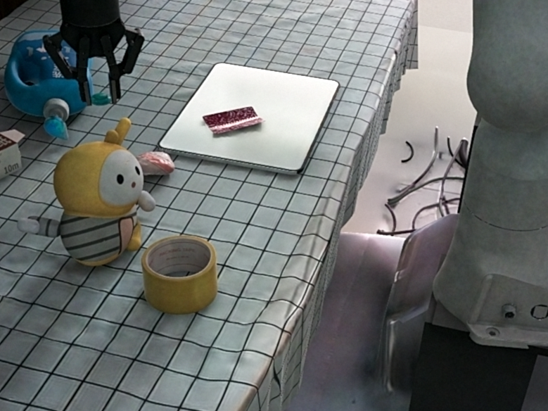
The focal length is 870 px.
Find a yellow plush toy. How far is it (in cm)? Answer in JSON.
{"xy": [98, 174], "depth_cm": 100.9}
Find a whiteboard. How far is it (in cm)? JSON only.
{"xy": [257, 148], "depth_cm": 131.9}
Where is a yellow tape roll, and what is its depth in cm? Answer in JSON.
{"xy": [155, 285], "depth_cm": 100.8}
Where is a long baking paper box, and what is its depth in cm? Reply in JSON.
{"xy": [0, 155], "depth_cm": 120.4}
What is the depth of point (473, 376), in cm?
109.0
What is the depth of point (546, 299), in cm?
100.2
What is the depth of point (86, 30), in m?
1.142
